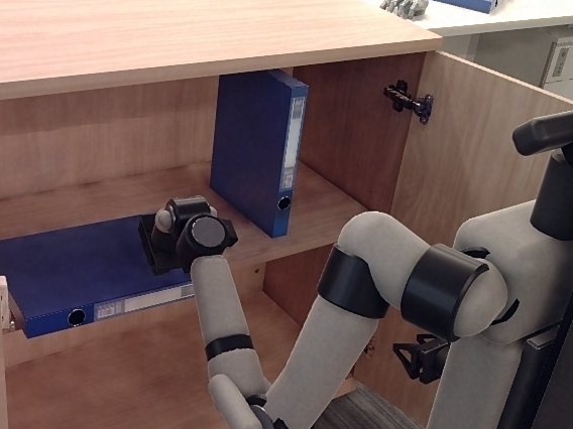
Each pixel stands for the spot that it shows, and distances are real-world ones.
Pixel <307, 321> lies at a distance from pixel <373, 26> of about 0.76 metres.
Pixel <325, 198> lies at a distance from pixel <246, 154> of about 0.25 metres.
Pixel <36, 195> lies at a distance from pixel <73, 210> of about 0.09 metres.
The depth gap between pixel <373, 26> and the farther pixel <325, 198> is 0.26 metres.
